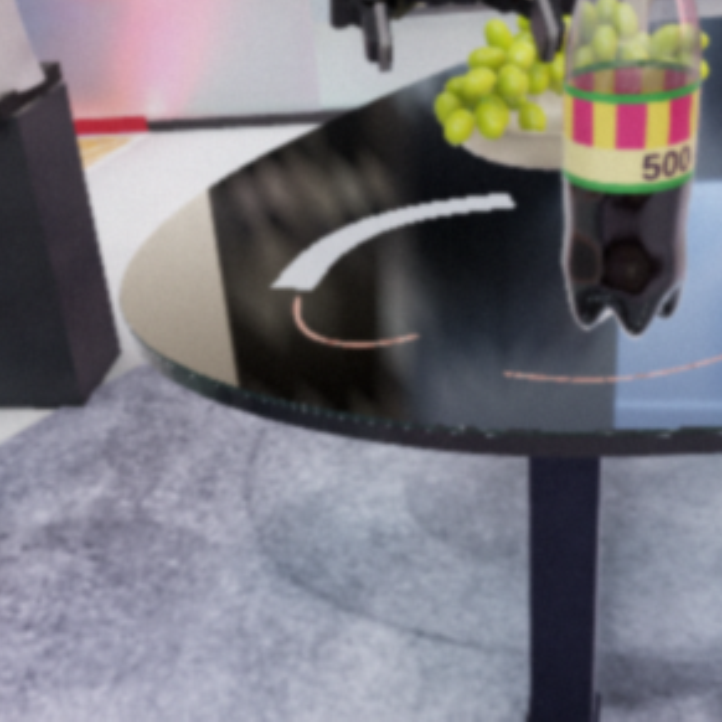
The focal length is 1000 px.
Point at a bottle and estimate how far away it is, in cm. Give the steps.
Location: (616, 244)
Opposite edges: (563, 92), (699, 93)
Size in pixels = √((699 − 563)² + (93 − 92)²) = 136 px
Actual size ≈ 6.2 cm
Depth = focal length × actual size ÷ size in pixels = 1000 × 6.2 ÷ 136 = 45.6 cm
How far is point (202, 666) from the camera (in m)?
0.842
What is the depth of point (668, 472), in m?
1.004
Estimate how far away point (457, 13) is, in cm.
206.7
